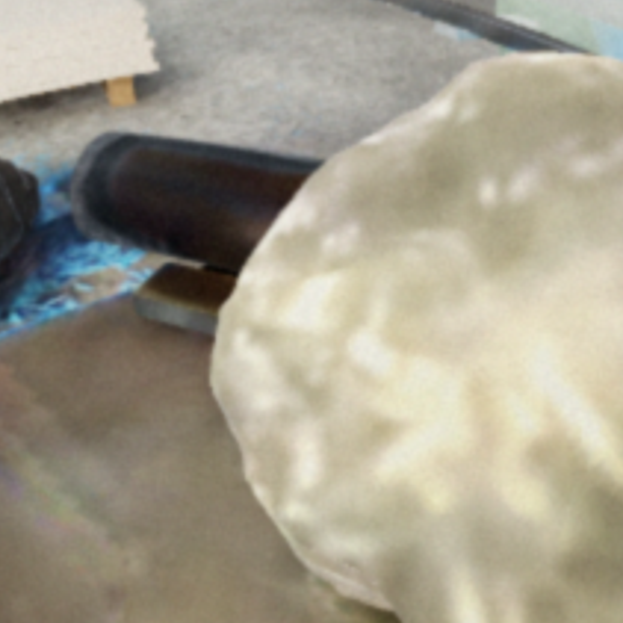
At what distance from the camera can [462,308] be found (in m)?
0.104

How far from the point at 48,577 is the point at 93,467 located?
0.039 metres

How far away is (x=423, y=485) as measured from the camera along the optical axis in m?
0.092

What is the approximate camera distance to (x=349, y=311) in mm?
117

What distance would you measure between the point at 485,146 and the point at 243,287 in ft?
0.181

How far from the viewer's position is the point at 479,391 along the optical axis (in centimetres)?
9.2

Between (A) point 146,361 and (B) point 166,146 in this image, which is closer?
(A) point 146,361

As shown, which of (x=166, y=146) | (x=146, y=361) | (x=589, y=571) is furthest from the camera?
(x=166, y=146)

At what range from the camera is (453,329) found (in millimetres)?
103

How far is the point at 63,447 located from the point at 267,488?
0.129m

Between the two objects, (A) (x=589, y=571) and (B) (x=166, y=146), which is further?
(B) (x=166, y=146)

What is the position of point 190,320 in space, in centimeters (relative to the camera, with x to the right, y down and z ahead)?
(-4.1, 0.3, 25.7)

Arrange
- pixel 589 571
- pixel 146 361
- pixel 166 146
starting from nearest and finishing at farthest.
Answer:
pixel 589 571 → pixel 146 361 → pixel 166 146

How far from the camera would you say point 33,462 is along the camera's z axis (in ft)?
0.689

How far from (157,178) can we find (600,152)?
202mm

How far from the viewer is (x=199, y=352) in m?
0.251

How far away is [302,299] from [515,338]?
0.043 metres

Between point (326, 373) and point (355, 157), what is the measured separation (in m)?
0.047

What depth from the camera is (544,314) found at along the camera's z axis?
0.308ft

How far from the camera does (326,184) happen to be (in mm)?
142

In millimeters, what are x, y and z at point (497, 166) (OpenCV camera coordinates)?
(28, -22, 112)

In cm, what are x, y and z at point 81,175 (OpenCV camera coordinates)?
(-8.9, -5.5, 28.3)
